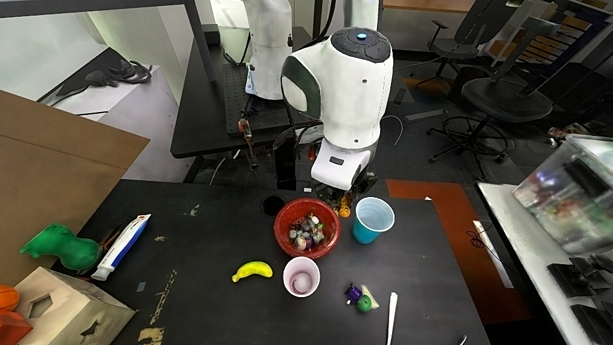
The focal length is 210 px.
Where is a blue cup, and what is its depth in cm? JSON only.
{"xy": [373, 215], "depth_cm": 59.3}
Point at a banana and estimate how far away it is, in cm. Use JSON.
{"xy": [254, 266], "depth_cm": 51.3}
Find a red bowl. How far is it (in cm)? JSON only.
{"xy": [282, 238], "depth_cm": 54.0}
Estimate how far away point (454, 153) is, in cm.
195.2
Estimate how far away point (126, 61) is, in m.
1.183
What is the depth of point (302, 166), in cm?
177.1
